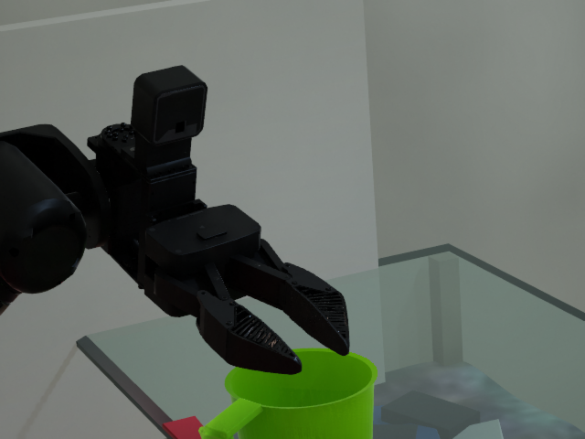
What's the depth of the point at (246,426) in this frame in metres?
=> That's 1.27 metres.
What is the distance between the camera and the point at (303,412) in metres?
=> It's about 1.24 metres away.
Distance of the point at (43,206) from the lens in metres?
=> Estimated at 1.22 metres.
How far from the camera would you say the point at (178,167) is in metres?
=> About 1.25 metres.
